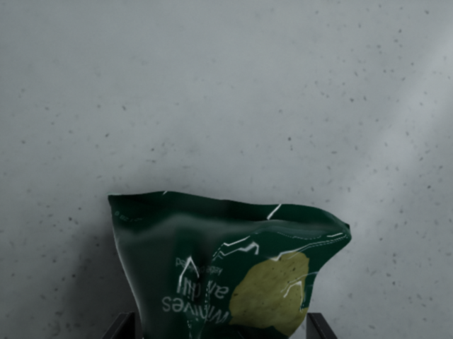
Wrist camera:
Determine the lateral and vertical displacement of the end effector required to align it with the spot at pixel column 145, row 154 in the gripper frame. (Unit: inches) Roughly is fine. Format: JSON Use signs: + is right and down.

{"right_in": -2, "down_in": -4}

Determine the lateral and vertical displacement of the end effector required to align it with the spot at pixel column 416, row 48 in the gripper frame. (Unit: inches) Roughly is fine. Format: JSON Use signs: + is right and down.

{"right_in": 5, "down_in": -7}

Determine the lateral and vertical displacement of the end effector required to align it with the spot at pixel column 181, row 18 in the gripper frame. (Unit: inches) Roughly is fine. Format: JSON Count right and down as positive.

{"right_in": -1, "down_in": -7}

